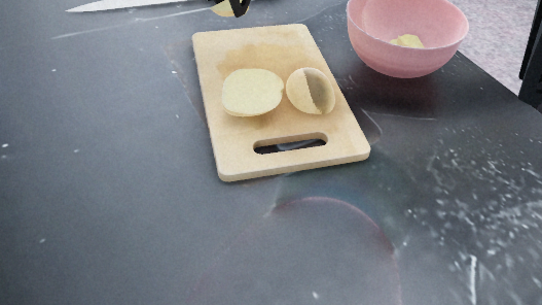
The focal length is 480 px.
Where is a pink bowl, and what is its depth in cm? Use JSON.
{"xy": [370, 32], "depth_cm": 66.1}
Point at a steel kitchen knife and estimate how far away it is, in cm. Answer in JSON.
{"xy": [122, 3], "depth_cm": 71.0}
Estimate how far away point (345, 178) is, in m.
0.484
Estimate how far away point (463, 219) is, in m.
0.454
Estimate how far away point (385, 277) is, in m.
0.404
